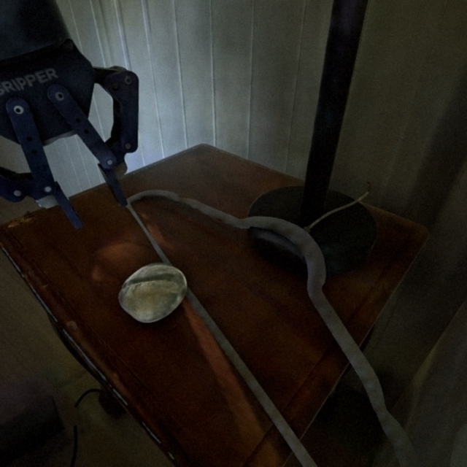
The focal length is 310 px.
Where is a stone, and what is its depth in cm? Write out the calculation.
Location: (157, 279)
Endpoints: (130, 314), (176, 268)
Apparent span = sqrt((176 - 130)**2 + (314 - 268)**2) = 65 px
Real span ~ 5.7 cm
Distance = focal length * real span / apparent span = 310 * 5.7 / 65 = 27.2 cm
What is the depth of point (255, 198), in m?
0.441
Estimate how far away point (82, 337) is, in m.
0.270
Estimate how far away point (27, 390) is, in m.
0.747
